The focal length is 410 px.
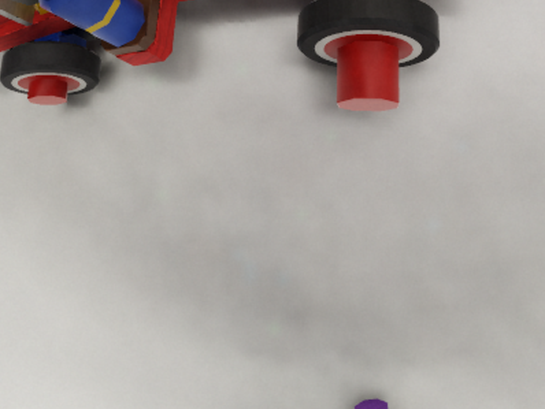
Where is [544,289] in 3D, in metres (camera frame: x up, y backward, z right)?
(-0.034, -0.137, 0.108)

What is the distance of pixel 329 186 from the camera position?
0.16 meters

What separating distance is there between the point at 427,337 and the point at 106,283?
0.484 feet

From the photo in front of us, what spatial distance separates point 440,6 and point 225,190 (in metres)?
0.12

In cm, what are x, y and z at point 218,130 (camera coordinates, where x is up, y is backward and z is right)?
(3.0, -17.0, -2.3)

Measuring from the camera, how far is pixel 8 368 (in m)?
0.21

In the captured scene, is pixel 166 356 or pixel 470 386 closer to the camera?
pixel 470 386

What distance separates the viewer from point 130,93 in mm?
181

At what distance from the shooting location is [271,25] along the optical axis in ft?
0.54

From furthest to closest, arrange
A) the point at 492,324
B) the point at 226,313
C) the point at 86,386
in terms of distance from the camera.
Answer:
the point at 86,386, the point at 226,313, the point at 492,324

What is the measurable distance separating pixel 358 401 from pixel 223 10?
0.18 meters

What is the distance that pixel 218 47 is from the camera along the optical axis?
6.66 inches

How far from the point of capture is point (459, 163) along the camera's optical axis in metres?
0.14

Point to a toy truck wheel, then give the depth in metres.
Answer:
(355, 23), 0.109 metres

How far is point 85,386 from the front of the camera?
195mm

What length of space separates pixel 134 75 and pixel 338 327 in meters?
0.14

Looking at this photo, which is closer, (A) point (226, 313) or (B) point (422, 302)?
(B) point (422, 302)

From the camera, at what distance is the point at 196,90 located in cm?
17.2
